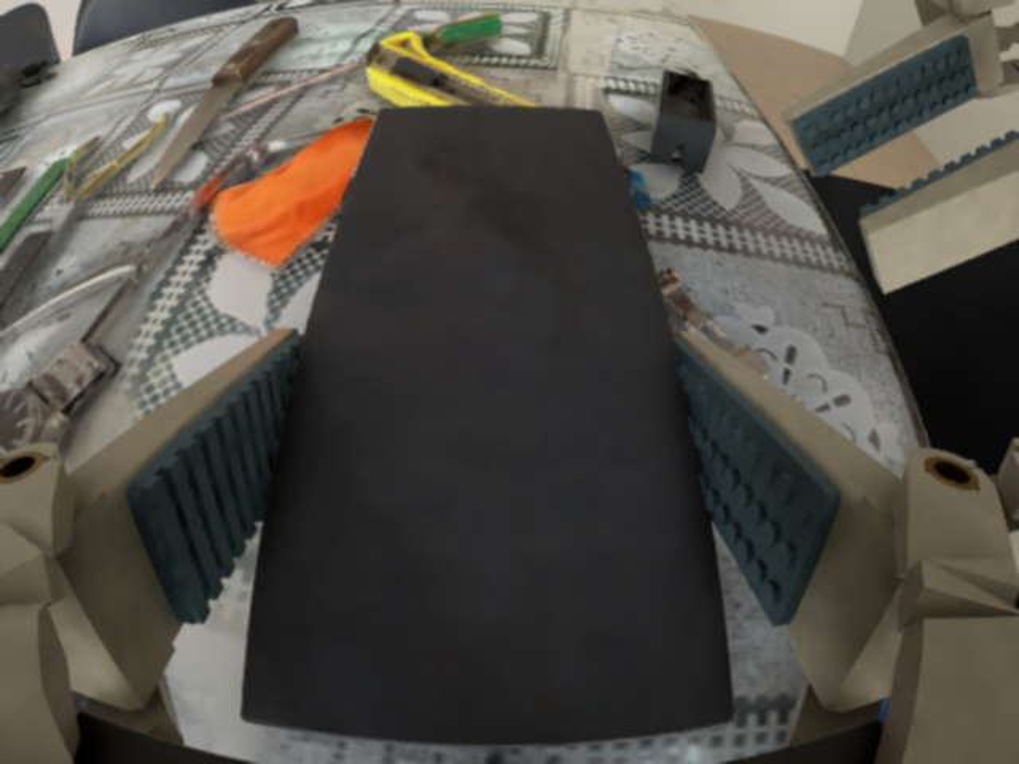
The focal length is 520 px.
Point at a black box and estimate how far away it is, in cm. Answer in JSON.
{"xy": [497, 516], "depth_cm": 7.1}
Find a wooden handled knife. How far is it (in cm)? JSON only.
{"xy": [249, 58], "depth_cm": 24.1}
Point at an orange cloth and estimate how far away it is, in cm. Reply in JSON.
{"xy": [250, 225], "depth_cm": 16.8}
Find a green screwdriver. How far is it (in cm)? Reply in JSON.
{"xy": [460, 31], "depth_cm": 25.5}
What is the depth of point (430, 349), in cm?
8.6
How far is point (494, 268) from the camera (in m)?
0.098
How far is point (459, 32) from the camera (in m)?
0.255
